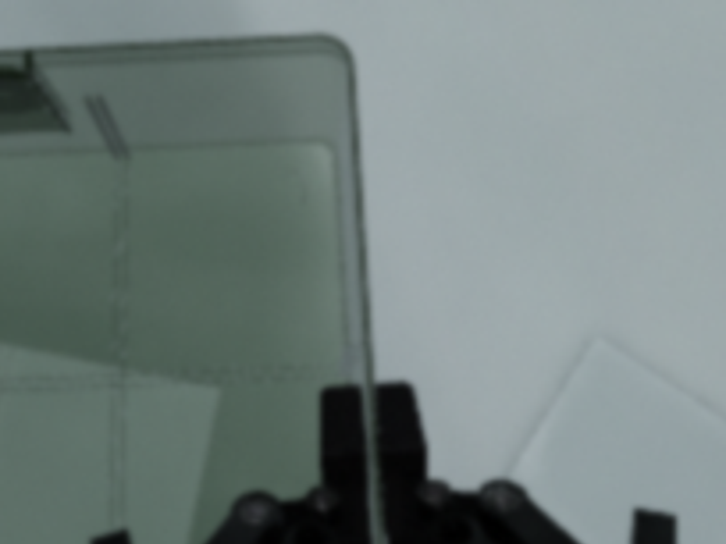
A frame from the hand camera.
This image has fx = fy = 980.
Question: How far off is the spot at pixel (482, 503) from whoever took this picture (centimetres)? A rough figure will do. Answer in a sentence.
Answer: Relative to the camera, the spot at pixel (482, 503) sits at a depth of 15 centimetres.

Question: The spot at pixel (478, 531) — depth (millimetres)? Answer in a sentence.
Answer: Looking through the camera, the spot at pixel (478, 531) is about 146 millimetres away.

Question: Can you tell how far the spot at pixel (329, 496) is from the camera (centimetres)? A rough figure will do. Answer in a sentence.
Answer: From where the picture was taken, the spot at pixel (329, 496) is about 15 centimetres away.

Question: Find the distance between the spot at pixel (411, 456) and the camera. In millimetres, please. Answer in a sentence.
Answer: The estimated depth of the spot at pixel (411, 456) from the camera is 161 millimetres.

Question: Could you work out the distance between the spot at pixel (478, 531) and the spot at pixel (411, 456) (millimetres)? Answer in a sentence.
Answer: The spot at pixel (411, 456) lies at a distance from the spot at pixel (478, 531) of about 19 millimetres.

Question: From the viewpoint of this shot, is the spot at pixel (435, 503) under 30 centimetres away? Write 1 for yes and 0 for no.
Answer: 1

